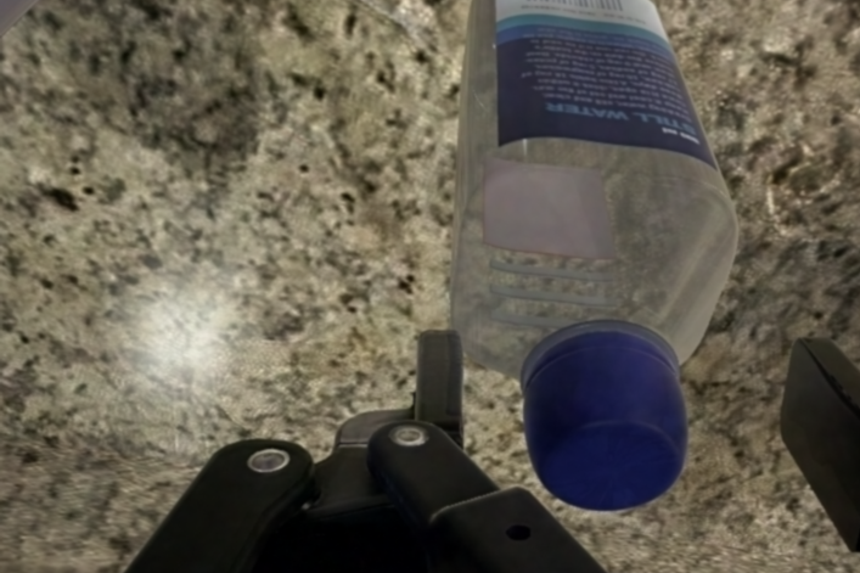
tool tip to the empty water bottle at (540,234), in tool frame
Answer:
1.4cm left / 2.4cm up / 1.3cm forward
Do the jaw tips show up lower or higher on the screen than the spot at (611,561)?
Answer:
Higher
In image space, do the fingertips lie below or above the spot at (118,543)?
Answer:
Above
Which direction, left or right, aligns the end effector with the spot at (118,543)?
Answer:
Left
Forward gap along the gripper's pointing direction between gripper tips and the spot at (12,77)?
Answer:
16.4cm
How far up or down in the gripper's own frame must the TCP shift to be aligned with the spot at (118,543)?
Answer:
18.1cm down
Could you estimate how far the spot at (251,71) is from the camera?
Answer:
30.5cm
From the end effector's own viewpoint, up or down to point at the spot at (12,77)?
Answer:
Up
